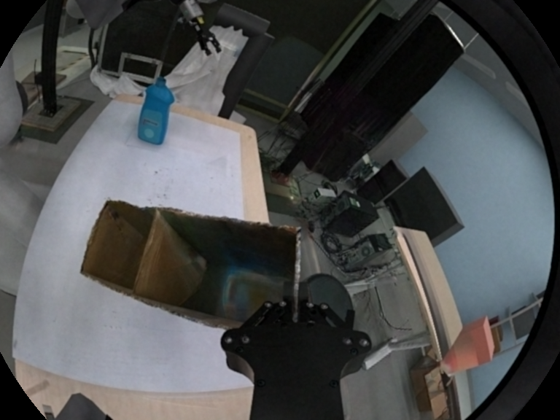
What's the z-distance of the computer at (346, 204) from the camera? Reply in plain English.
Judging by eye, the computer at (346, 204) is 1.598 m from the camera.
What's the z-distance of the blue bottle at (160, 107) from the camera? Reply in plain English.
Judging by eye, the blue bottle at (160, 107) is 0.438 m from the camera.
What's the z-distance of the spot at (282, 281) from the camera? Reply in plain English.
Judging by eye, the spot at (282, 281) is 0.319 m from the camera.
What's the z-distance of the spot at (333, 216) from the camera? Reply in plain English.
Judging by eye, the spot at (333, 216) is 1.699 m from the camera.
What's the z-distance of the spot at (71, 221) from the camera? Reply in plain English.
Judging by eye, the spot at (71, 221) is 0.297 m from the camera.
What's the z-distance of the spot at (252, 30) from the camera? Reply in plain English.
Judging by eye, the spot at (252, 30) is 1.162 m from the camera.
